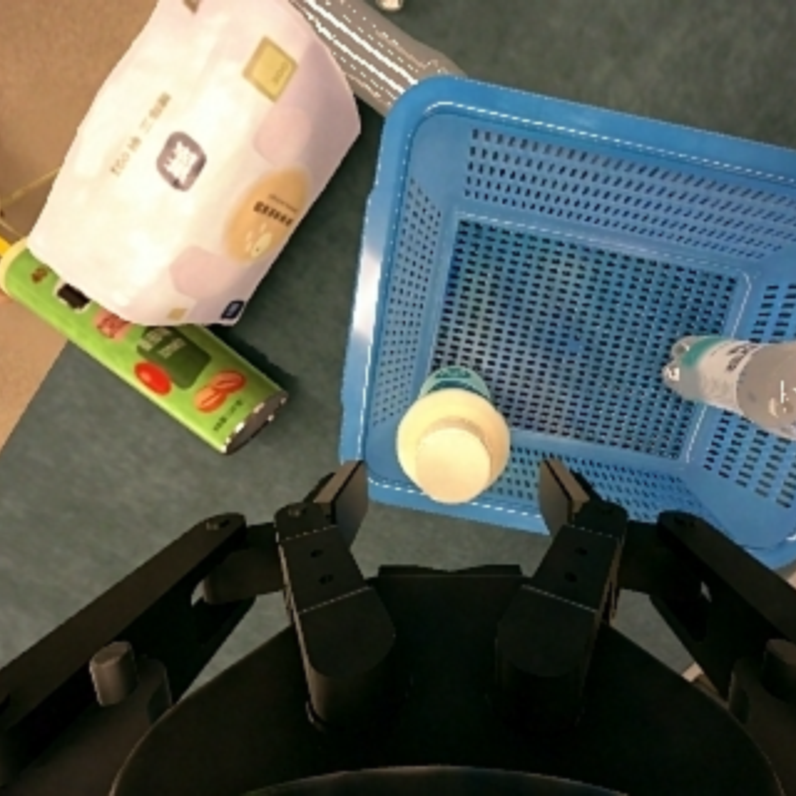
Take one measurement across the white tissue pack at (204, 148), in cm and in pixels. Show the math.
True span ≈ 19.8 cm
Opposite edges: (102, 305), (295, 10)
Span in the image = √((295 − 102)² + (305 − 10)²) = 353 px
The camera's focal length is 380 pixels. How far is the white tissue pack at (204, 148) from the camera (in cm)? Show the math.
Depth = focal length × true span ÷ span in the image = 380 × 19.8 ÷ 353 = 21.3 cm
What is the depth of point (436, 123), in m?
0.223
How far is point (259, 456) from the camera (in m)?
0.366
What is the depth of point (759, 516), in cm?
29.3
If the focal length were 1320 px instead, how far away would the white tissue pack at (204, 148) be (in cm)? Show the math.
Depth = focal length × true span ÷ span in the image = 1320 × 19.8 ÷ 353 = 74.0 cm
